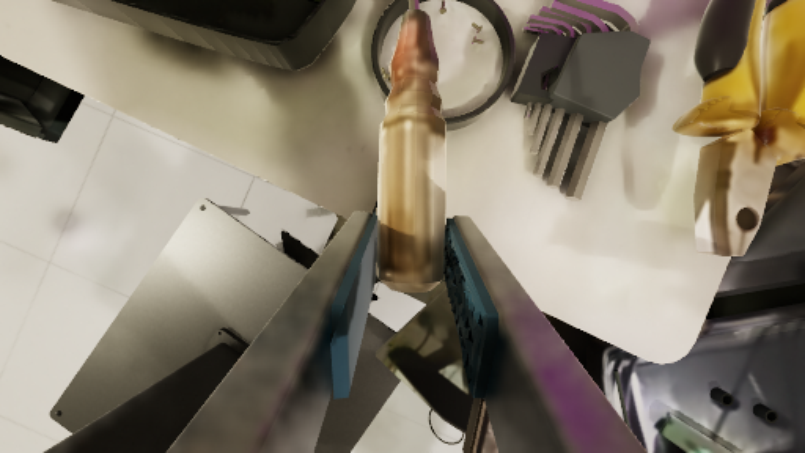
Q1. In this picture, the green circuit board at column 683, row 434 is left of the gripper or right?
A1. Right

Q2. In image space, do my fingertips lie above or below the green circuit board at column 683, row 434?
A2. Above

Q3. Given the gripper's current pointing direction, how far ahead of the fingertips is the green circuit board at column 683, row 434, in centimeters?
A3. Around 5.9 centimeters

